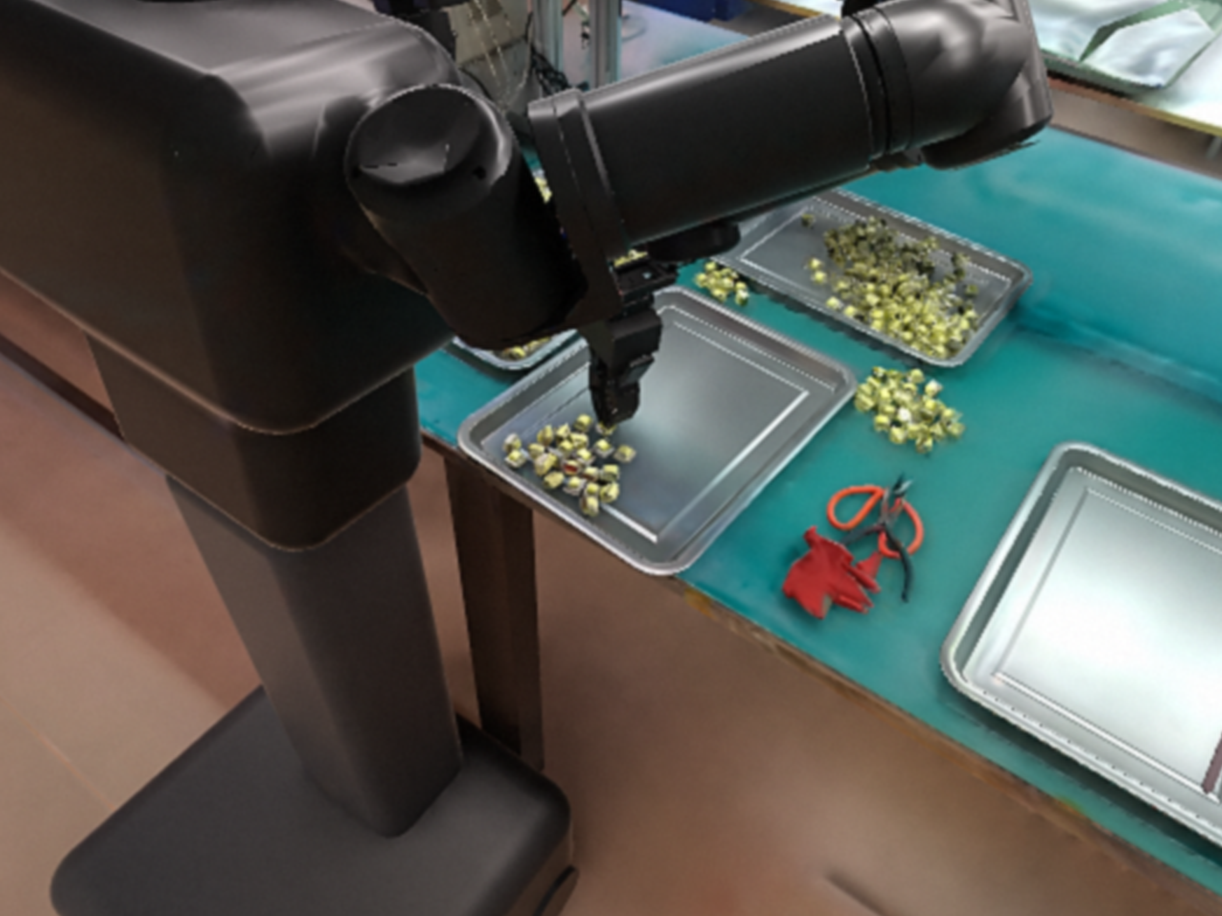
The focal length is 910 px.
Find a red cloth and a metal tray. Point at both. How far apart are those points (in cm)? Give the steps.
Red cloth: pixel (832, 583), depth ≈ 82.3 cm
Metal tray: pixel (1094, 669), depth ≈ 79.6 cm
Gap in the image plane ≈ 23.6 cm
Depth gap = 82.3 − 79.6 = 2.7 cm
Total distance = √(gap in the image plane² + depth gap²) = √(23.6² + 2.7²) = 23.8 cm
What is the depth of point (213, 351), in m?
0.51
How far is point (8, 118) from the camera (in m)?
0.51
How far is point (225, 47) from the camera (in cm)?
47.2
